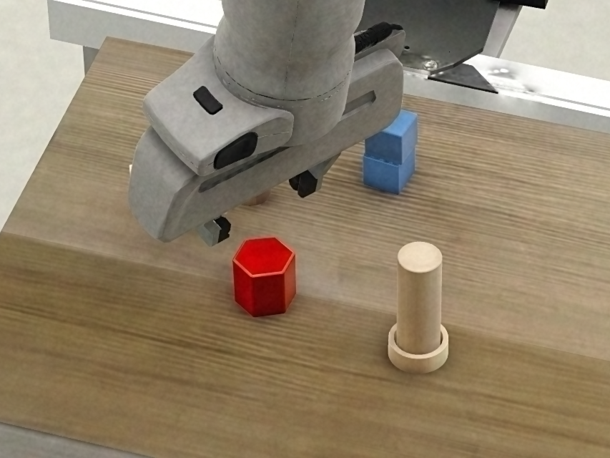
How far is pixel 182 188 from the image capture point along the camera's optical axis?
71.85 inches

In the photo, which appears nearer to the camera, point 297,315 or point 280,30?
point 280,30

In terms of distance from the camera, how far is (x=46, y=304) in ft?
6.600

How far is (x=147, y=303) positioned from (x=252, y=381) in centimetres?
10.5

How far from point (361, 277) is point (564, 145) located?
202 millimetres

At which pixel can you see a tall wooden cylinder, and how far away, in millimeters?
(415, 256), 1911 millimeters

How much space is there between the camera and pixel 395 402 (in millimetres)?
1937

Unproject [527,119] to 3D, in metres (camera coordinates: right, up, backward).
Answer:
(0.163, 0.080, -2.147)

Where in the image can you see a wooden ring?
(437,358)

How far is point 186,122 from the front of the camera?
1811mm

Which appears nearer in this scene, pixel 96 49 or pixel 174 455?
pixel 174 455

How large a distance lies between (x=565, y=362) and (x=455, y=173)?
20.3cm

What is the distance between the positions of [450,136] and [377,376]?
251 millimetres

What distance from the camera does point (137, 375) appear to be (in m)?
1.960

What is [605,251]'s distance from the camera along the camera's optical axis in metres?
2.042

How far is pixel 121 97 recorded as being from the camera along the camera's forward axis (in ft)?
7.131

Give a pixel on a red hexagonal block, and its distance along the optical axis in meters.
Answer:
(275,278), 1.976 meters

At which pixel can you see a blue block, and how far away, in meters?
(393, 177), 2.079 meters

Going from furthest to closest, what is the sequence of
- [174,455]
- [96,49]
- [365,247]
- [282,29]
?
[96,49], [365,247], [174,455], [282,29]

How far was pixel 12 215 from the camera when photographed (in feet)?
6.822

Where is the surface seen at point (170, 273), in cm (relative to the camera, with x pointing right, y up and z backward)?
(-9.3, -3.1, -203.2)
